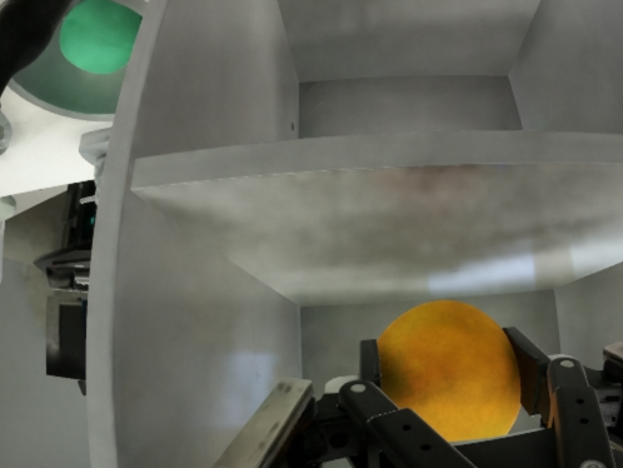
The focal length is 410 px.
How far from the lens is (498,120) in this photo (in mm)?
391

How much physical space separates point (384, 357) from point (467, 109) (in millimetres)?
341

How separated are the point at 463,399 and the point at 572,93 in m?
0.275

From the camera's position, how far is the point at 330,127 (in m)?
0.414

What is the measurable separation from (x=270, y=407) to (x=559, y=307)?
1.060ft

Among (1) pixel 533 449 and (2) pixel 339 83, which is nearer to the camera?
(1) pixel 533 449

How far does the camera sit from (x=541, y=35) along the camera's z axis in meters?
0.306

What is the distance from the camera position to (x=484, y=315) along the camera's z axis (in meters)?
0.151

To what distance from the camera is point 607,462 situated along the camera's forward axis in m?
0.058

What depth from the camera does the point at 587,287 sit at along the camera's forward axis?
271mm

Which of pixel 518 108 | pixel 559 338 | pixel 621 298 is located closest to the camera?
pixel 621 298

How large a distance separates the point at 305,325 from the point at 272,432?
0.892 feet

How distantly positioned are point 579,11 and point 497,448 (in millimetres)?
310

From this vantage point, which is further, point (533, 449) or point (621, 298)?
point (621, 298)

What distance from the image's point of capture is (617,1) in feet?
0.600

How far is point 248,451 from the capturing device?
8.3cm

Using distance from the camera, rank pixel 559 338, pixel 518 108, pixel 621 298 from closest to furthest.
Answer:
pixel 621 298 → pixel 559 338 → pixel 518 108

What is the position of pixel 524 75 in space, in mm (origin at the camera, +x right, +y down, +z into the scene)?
(215, -164, 359)

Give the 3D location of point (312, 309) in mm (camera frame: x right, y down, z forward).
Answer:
(0, 67, 363)

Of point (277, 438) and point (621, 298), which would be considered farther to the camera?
point (621, 298)

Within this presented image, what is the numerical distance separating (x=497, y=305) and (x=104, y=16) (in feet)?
1.302

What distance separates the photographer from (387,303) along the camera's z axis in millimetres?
355

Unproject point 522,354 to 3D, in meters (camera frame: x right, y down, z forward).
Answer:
(0.075, 0.043, 0.130)
